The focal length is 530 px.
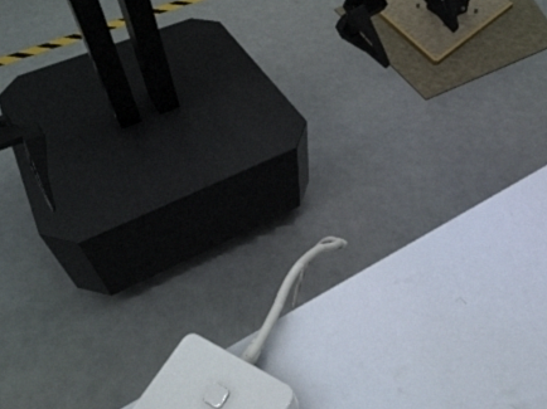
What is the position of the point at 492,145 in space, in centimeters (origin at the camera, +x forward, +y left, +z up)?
(145.4, -61.2, 16.6)

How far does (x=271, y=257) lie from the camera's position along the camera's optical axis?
4.207 feet

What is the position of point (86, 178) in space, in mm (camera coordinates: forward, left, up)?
(1142, 395, 57)

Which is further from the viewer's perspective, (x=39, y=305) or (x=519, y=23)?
(x=519, y=23)

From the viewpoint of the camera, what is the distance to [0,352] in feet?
3.891

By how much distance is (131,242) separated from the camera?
1.109m

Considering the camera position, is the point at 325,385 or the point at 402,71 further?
the point at 402,71

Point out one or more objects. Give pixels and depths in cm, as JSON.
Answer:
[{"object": "white power strip cord", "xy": [280, 301], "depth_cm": 39.2}]

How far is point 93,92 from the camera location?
4.329 feet

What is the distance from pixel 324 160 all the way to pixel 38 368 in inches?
33.38

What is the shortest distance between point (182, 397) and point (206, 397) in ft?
0.051

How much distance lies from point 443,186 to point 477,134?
233mm

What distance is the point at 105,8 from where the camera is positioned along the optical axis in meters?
2.037

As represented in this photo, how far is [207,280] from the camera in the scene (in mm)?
1258

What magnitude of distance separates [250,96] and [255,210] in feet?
0.908

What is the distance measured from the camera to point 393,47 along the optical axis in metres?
1.751

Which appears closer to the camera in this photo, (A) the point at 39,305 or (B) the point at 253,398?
(B) the point at 253,398

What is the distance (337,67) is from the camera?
171.7 cm
